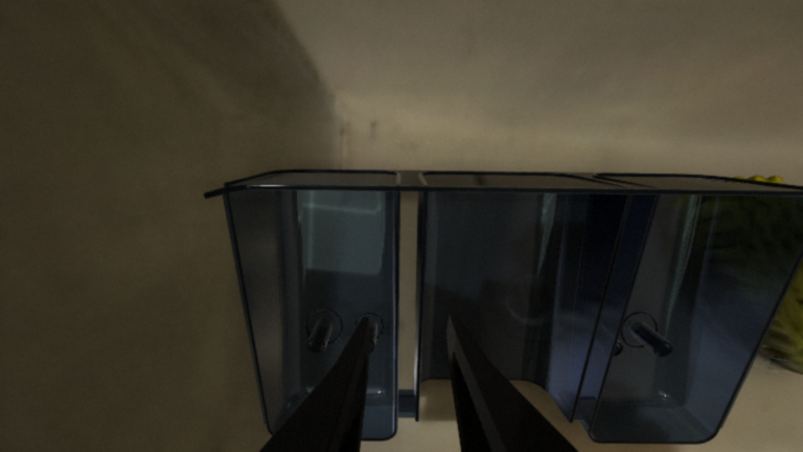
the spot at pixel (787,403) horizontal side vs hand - right
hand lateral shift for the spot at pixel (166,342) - left 13 cm
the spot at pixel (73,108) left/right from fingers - left 13 cm
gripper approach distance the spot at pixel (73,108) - 4 cm
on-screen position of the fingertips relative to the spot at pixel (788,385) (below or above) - above
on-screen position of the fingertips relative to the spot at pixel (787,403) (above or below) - above
